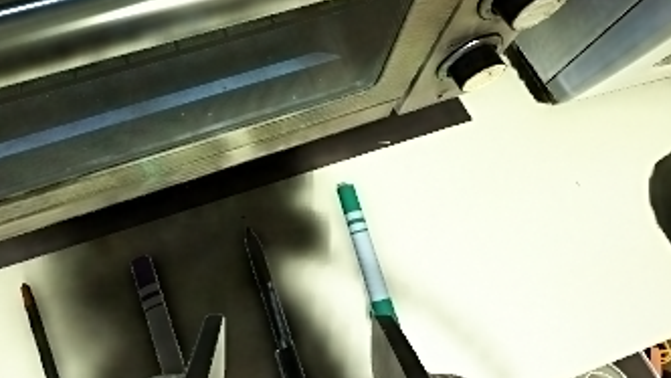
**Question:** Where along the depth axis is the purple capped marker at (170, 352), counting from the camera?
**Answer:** ~25.3 centimetres

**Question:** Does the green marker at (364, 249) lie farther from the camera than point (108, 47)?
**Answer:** yep

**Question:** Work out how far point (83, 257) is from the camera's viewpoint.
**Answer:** ~27.1 centimetres

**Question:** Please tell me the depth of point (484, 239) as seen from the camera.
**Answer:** ~32.3 centimetres

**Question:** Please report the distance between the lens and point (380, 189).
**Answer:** ~32.3 centimetres

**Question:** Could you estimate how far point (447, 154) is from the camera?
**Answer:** ~34.2 centimetres

